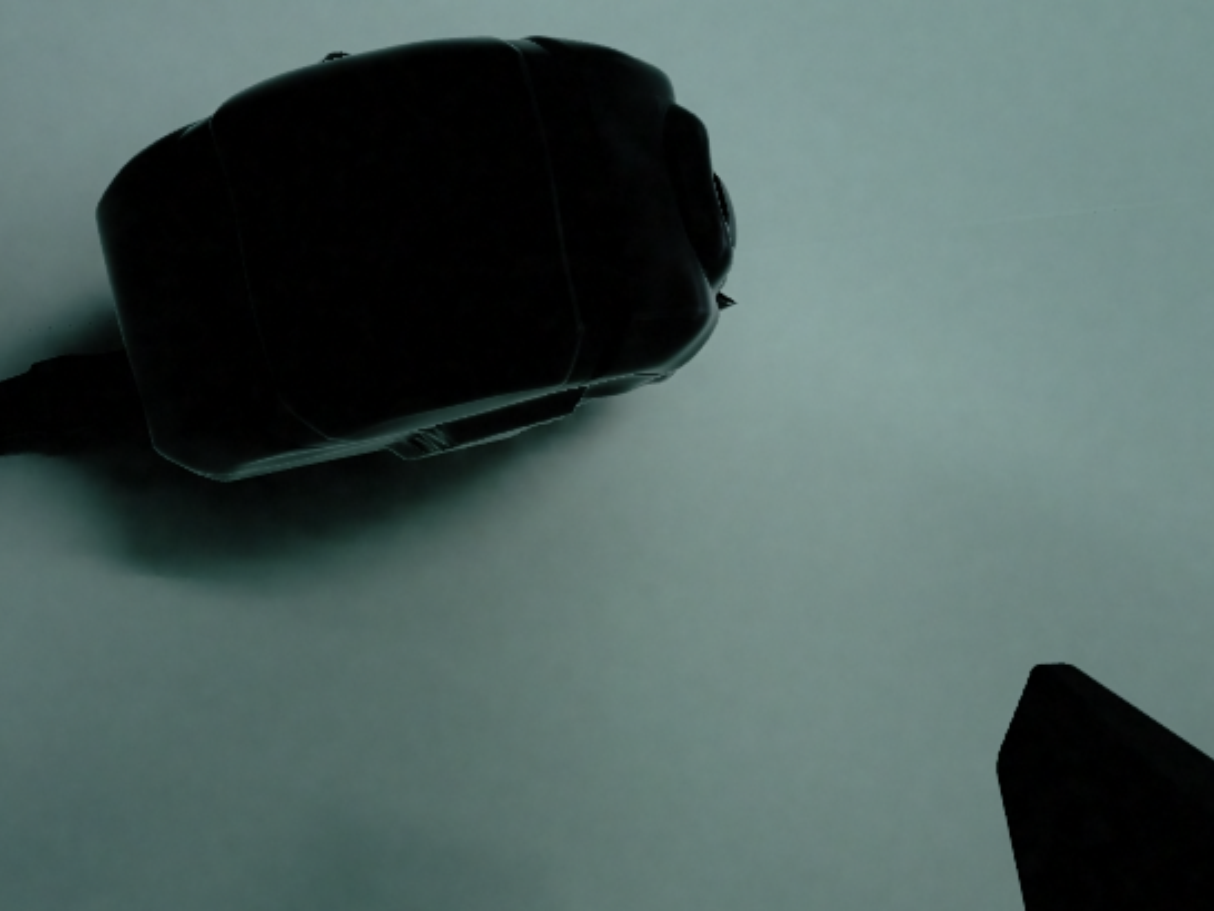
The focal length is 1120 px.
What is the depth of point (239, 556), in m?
0.20
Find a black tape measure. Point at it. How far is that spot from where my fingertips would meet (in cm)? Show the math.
Where the fingertips would meet: at (459, 712), depth ≈ 10.0 cm
Black tape measure: at (552, 183), depth ≈ 12.7 cm
Forward = object depth − fingertip depth = 12.7 − 10.0 = 2.7 cm
Right of the fingertips ≈ 0.9 cm
Down from the fingertips ≈ -5.6 cm
Total distance = √(forward² + right² + down²) = √(2.7² + 0.9² + (-5.6)²) = 6.3 cm
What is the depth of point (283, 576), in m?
0.20
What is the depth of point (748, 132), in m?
0.23
